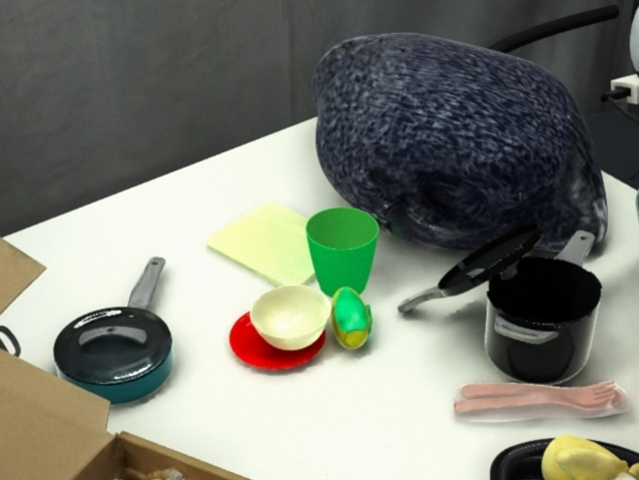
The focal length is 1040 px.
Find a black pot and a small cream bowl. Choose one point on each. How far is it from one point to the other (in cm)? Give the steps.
Black pot: at (564, 295), depth ≈ 108.8 cm
Small cream bowl: at (286, 328), depth ≈ 108.0 cm
Offset in the image plane ≈ 29.3 cm
Depth offset = 108.8 − 108.0 = 0.8 cm
Straight-line distance = √(offset in the image plane² + depth offset²) = √(29.3² + 0.8²) = 29.3 cm
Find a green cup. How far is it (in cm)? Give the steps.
Position in the image: (341, 261)
Edges: (310, 255), (375, 248)
Size in the image = √((375 − 310)² + (255 − 248)²) = 65 px
Real size ≈ 6.9 cm
Depth = focal length × real size / size in the image = 1040 × 6.9 / 65 = 110.4 cm
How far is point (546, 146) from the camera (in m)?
1.16
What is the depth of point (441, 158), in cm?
110.4
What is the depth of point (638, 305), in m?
1.15
